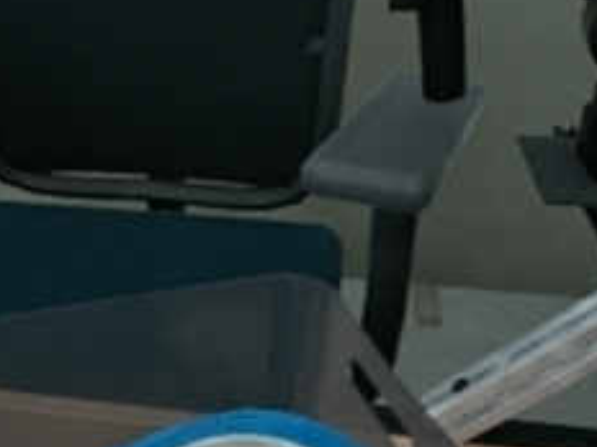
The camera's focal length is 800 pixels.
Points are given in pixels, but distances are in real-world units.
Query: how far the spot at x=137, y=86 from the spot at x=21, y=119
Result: 0.156 metres
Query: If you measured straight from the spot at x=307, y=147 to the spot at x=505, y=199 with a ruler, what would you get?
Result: 1.168 metres
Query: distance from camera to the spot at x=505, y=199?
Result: 1.996 metres
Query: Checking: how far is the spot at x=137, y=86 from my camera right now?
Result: 0.936 metres
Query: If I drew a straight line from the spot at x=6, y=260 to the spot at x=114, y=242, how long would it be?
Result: 0.123 metres
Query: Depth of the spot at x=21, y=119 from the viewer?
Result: 0.961 metres
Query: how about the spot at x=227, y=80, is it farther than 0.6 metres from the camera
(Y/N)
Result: Y
